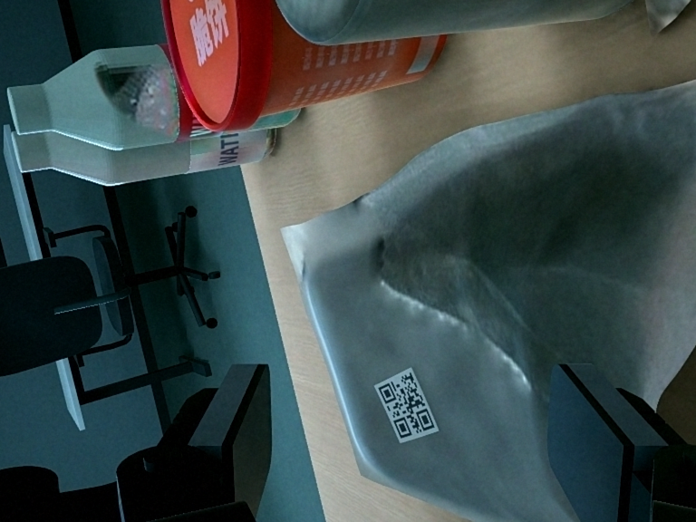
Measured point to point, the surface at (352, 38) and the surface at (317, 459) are four hundred sixty-three millimetres apart.
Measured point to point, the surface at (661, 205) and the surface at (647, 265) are seventeen millimetres apart.
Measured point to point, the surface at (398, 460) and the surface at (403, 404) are thirty-five millimetres apart.
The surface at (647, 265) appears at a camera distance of one hundred ninety millimetres.
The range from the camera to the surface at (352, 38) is one hundred seventy-six millimetres.
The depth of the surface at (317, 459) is five hundred eighty-two millimetres.
